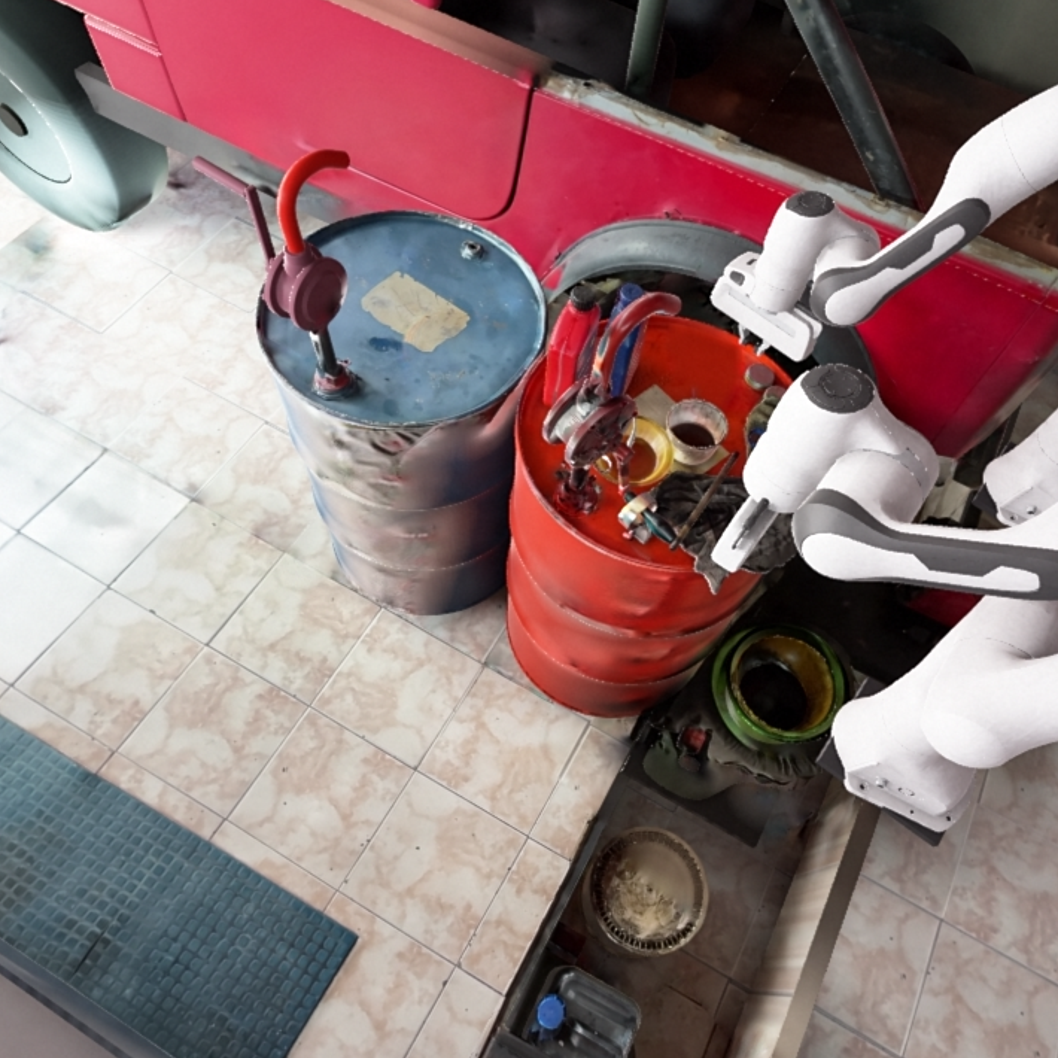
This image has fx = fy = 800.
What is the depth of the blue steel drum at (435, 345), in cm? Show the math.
True span ≈ 56.1 cm
Edge pixels: (281, 400), (548, 305)
Apparent span = √((548 - 281)² + (400 - 305)²) = 283 px
Depth = focal length × true span / apparent span = 800 × 56.1 / 283 = 158.6 cm
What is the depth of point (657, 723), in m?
2.095
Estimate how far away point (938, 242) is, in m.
1.107
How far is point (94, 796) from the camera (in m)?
1.917
